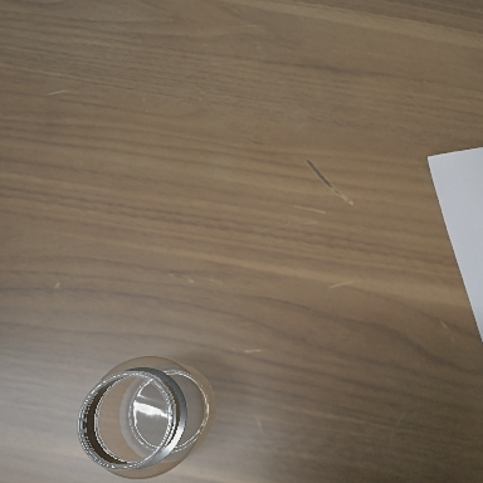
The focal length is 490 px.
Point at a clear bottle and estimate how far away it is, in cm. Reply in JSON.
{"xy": [169, 433], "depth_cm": 16.9}
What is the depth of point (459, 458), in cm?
24.7
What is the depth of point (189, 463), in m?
0.237
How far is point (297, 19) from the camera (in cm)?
31.9
